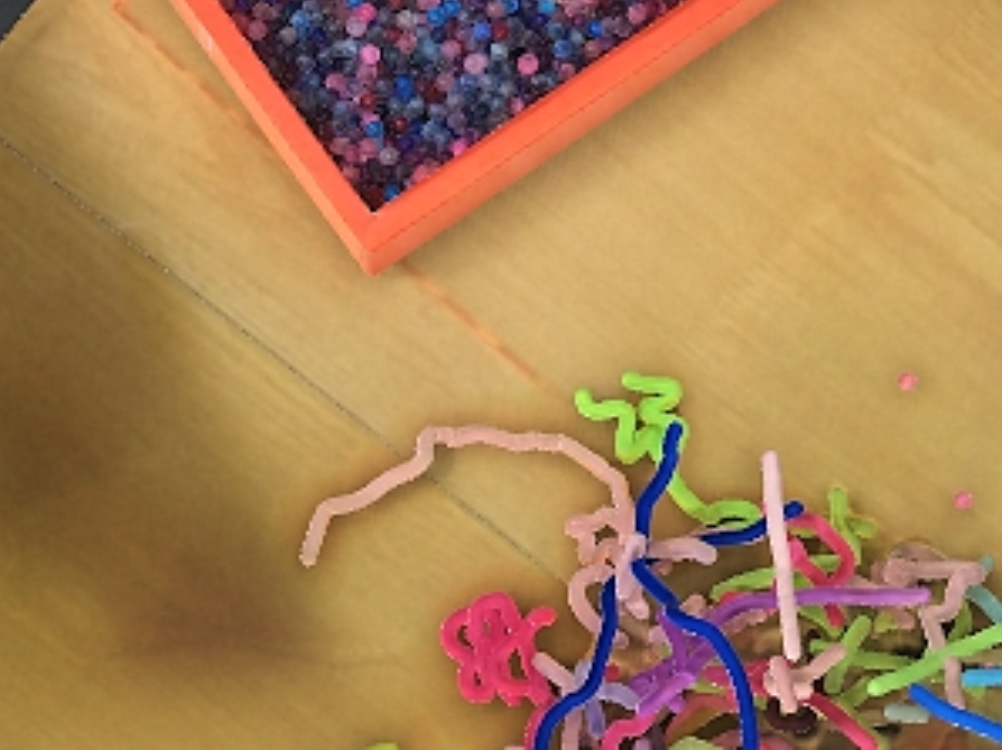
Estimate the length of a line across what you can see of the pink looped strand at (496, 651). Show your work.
Actual size ≈ 4.2 cm
Opposite edges: (494, 698), (499, 592)
Apparent size = √((499 - 494)² + (698 - 592)²) = 106 px
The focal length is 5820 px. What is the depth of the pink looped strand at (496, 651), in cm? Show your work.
Depth = focal length · actual size / apparent size = 5820 · 4.2 / 106 = 230.6 cm
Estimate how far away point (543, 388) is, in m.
2.342
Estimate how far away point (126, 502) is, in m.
2.331
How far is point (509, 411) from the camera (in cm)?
234.0
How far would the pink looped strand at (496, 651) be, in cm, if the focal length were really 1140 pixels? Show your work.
Depth = focal length · actual size / apparent size = 1140 · 4.2 / 106 = 45.2 cm
